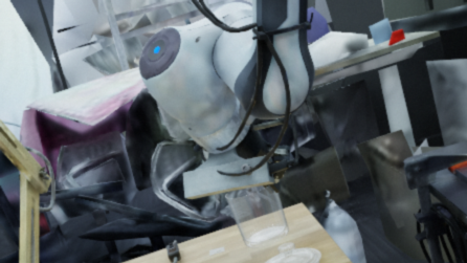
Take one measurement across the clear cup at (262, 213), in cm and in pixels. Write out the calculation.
Physical size ≈ 8.3 cm
Edges: (235, 222), (282, 207)
Size in pixels = √((282 - 235)² + (222 - 207)²) = 49 px
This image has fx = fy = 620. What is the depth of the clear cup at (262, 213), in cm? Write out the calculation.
Distance = focal length · physical size / size in pixels = 620 · 8.3 / 49 = 105.0 cm
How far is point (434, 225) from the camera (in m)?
1.008
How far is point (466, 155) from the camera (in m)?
0.979
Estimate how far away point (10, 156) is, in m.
0.897
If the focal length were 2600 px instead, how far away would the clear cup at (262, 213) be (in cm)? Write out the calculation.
Distance = focal length · physical size / size in pixels = 2600 · 8.3 / 49 = 440.4 cm
